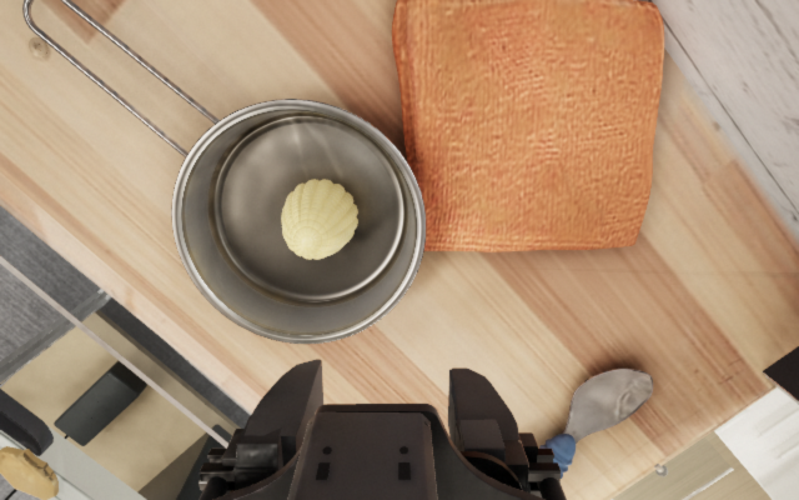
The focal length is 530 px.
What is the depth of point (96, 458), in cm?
87.7
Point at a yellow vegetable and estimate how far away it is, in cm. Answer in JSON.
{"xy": [311, 234], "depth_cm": 18.8}
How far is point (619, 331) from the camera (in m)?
0.248
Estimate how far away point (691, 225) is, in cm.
23.2
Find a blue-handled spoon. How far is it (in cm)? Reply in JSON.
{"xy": [587, 416], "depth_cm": 25.8}
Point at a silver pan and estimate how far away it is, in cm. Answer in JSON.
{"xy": [266, 149], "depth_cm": 21.8}
